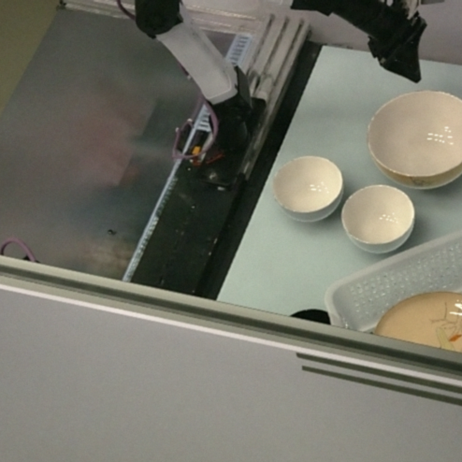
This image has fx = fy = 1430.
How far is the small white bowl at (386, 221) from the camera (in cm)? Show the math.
Real size ≈ 11.8 cm
Edge pixels: (341, 219), (414, 219)
Size in pixels = 414 - 341 = 73 px
Depth = focal length · real size / size in pixels = 1430 · 11.8 / 73 = 231.2 cm
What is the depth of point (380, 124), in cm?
243.7
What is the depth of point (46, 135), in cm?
265.1
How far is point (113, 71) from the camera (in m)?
2.713
